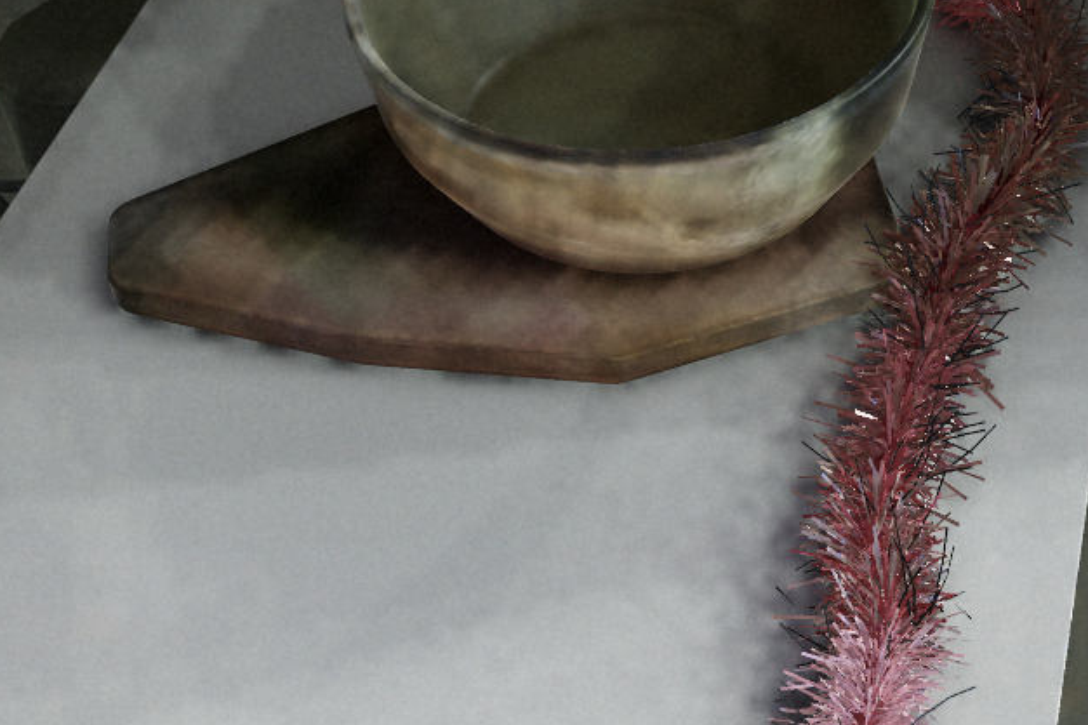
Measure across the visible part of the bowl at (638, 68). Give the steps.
Physical size ≈ 31.0 cm
Opposite edges: (349, 38), (924, 38)
Apparent size = 924 - 349 = 575 px
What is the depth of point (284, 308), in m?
1.147
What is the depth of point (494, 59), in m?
1.267
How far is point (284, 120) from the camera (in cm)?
129.1
